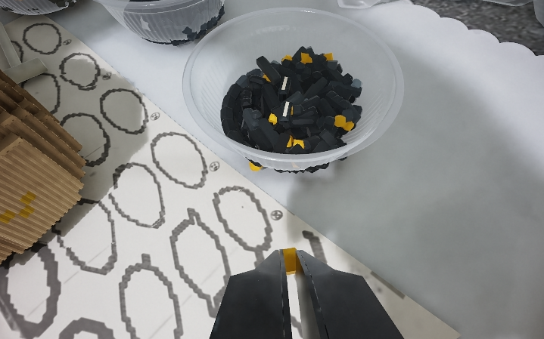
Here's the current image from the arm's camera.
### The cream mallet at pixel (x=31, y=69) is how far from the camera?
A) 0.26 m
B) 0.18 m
A)

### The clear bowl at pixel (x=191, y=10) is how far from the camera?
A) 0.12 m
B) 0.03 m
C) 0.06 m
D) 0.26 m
D)

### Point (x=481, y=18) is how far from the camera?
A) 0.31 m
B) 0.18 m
A)

